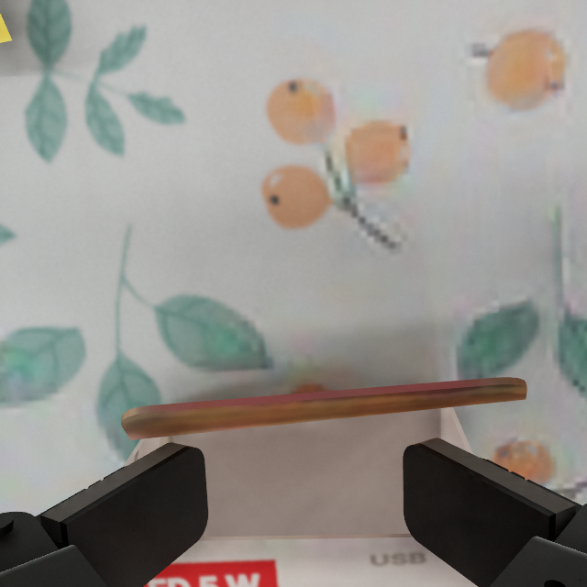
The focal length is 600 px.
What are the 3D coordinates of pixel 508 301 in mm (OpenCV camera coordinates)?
(75, 3, 210)

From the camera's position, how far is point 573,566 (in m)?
0.076

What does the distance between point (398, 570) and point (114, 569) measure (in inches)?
2.58

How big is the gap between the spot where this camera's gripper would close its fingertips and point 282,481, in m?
0.083

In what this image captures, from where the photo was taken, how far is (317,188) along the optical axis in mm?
205

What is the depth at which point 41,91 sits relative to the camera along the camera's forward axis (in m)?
0.203

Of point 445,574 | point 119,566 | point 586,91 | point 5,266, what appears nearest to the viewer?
point 119,566

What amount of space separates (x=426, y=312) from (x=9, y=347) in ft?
0.497

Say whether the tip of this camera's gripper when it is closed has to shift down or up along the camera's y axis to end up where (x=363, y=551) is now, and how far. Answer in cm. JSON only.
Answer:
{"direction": "down", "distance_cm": 1.9}

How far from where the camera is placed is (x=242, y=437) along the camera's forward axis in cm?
22.3

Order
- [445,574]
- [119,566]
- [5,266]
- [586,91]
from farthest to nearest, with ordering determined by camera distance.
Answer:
[5,266] > [586,91] > [445,574] > [119,566]

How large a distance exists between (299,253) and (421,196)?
0.150ft

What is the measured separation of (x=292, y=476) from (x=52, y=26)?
0.581 feet

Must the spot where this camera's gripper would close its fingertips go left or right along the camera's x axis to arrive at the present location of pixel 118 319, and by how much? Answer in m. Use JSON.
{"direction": "left", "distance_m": 0.066}

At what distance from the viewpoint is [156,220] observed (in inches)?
8.26

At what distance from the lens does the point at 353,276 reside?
0.691ft

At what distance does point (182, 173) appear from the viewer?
206 millimetres

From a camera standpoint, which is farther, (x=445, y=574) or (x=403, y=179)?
(x=403, y=179)

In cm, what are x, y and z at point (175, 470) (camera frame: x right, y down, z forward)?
(-2.5, 3.7, 12.6)

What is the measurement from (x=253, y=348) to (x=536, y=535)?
130mm

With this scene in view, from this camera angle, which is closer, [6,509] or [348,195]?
[348,195]

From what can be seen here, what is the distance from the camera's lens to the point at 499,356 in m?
0.214

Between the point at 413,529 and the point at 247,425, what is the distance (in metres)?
0.043

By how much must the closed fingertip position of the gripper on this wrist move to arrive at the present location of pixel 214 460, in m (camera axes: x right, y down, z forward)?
(-0.032, 0.022, 0.077)

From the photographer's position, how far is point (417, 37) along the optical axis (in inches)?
7.65

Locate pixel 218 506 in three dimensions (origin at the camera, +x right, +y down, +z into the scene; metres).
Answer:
(-0.028, 0.081, 0.229)

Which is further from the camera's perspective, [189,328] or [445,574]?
[189,328]
